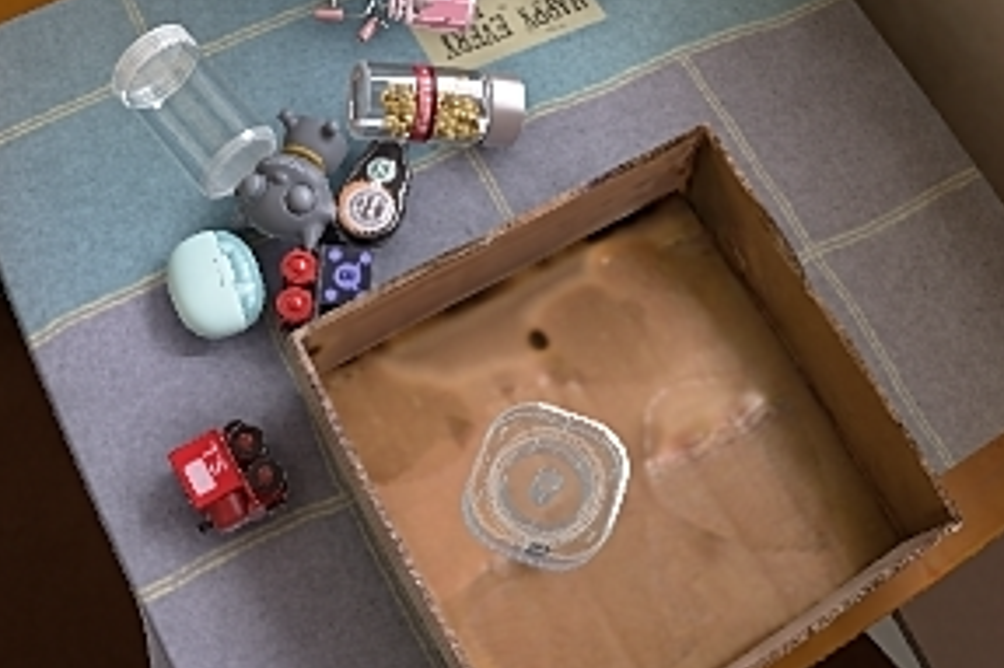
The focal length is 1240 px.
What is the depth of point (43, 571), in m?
1.097
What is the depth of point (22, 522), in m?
1.115
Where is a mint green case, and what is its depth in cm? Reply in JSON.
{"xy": [201, 271], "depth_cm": 63.6}
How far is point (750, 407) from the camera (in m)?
0.650
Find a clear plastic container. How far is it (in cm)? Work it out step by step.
Pixel: (557, 505)
Endpoints: (520, 562), (570, 413)
Size in the image = sqrt((570 - 520)^2 + (562 - 413)^2) = 157 px
Actual size: about 7.7 cm
Distance from the camera = focal length * actual size / size in the image = 1240 * 7.7 / 157 = 60.8 cm
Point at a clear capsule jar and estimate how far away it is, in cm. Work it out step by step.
Pixel: (442, 103)
Endpoints: (346, 98), (489, 108)
Size in the image = sqrt((489 - 346)^2 + (108 - 98)^2) = 143 px
Actual size: about 7.9 cm
Distance from the camera = focal length * actual size / size in the image = 1240 * 7.9 / 143 = 68.5 cm
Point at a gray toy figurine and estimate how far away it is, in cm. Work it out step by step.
Pixel: (288, 190)
Endpoints: (275, 237), (310, 115)
Size in the image = sqrt((310 - 275)^2 + (237 - 115)^2) = 127 px
Actual size: about 7.0 cm
Distance from the camera = focal length * actual size / size in the image = 1240 * 7.0 / 127 = 68.3 cm
